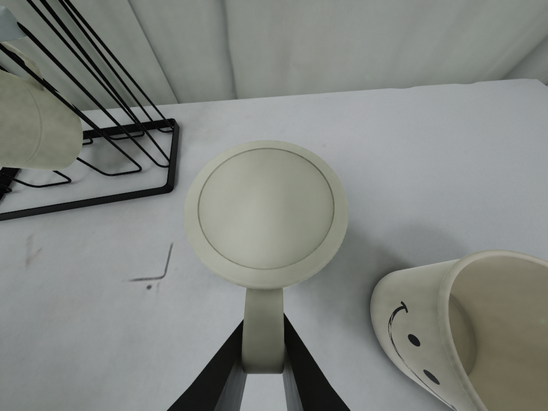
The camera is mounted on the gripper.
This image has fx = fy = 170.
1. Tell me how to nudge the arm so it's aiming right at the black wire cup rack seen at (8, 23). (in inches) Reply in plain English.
Getting the TCP in line with the black wire cup rack seen at (8, 23) takes 6.2 in left and 6.5 in up.
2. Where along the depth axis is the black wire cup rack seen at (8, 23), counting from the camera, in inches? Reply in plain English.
Along the camera's viewing axis, the black wire cup rack seen at (8, 23) is 4.0 in out.
